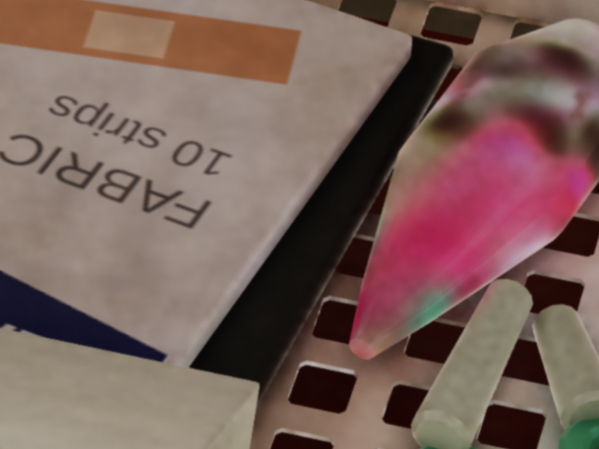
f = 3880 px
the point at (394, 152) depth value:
59.2 cm.
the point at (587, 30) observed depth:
59.4 cm.
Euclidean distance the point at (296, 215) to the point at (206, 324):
3.0 cm.
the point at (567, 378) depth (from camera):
54.8 cm.
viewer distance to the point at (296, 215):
57.8 cm.
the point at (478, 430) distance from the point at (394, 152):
5.6 cm.
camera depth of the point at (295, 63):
59.7 cm.
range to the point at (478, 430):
55.5 cm.
